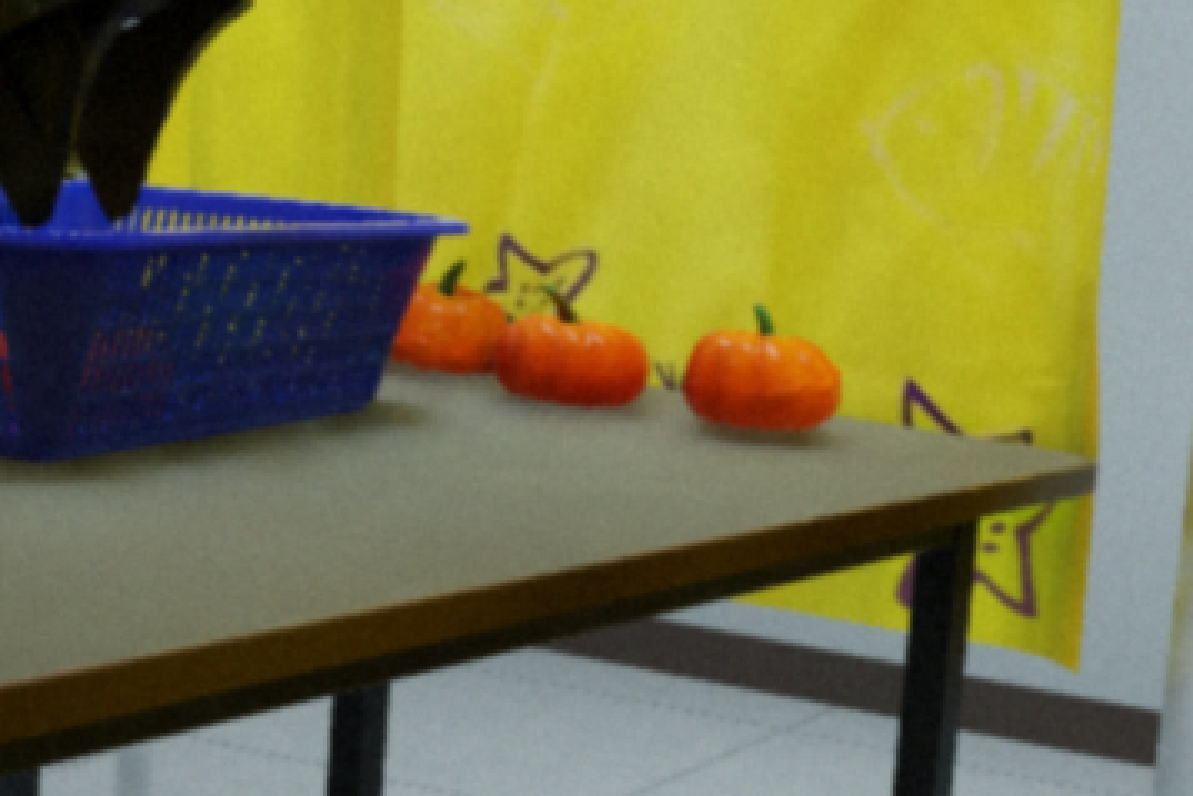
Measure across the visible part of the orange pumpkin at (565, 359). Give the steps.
Physical size: about 7.8 cm
Edges: (509, 326), (634, 399)
Size in pixels = sqrt((634 - 509)^2 + (399 - 326)^2) = 145 px
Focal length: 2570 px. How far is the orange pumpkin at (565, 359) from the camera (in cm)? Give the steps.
Depth = focal length * physical size / size in pixels = 2570 * 7.8 / 145 = 138.2 cm
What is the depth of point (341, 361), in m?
1.248
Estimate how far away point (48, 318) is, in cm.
102.5
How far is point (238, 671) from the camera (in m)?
0.784
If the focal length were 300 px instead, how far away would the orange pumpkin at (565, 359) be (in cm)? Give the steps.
Depth = focal length * physical size / size in pixels = 300 * 7.8 / 145 = 16.1 cm
